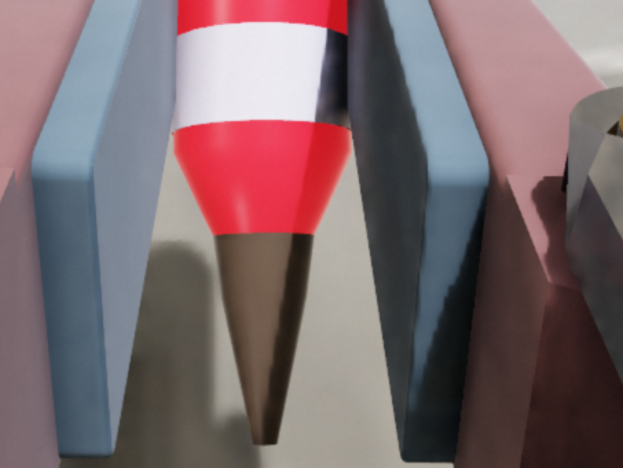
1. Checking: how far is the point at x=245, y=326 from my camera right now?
10.7 centimeters
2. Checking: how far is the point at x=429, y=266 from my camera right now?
5.8 centimeters
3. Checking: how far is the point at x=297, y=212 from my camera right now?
10.6 centimeters
